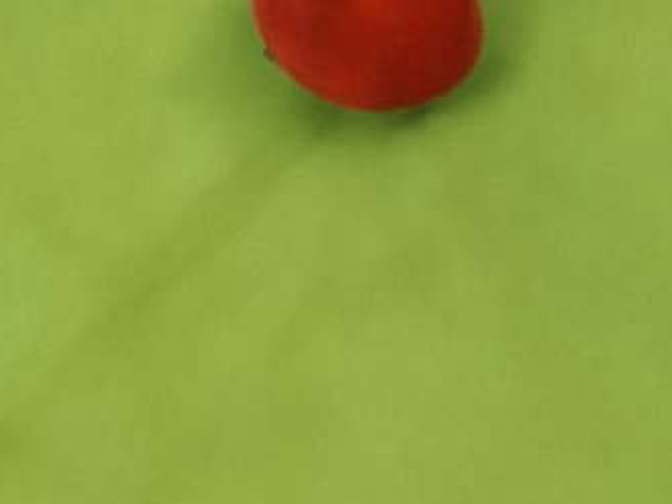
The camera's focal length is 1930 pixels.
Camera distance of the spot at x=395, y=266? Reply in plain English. About 35.8 cm from the camera.
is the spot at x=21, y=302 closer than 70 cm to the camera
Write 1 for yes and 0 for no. 1
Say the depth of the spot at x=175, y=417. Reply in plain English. Roughly 34.9 cm from the viewpoint.
